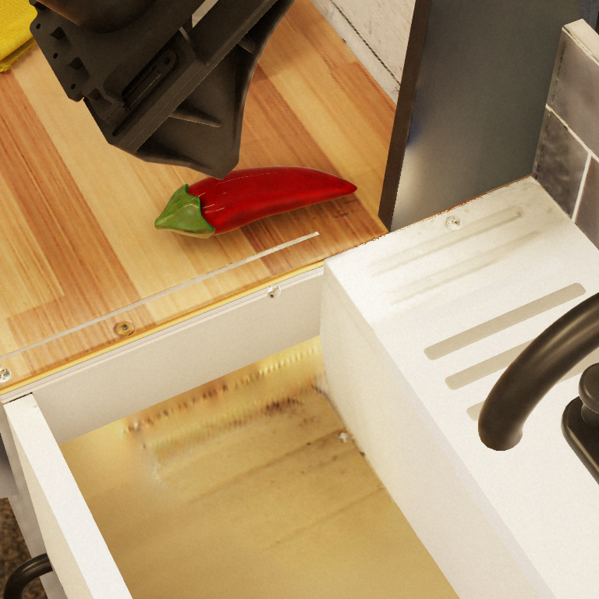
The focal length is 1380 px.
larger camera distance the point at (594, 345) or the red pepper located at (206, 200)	The red pepper located at (206, 200)
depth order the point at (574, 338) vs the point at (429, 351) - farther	The point at (429, 351)
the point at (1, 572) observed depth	113 cm
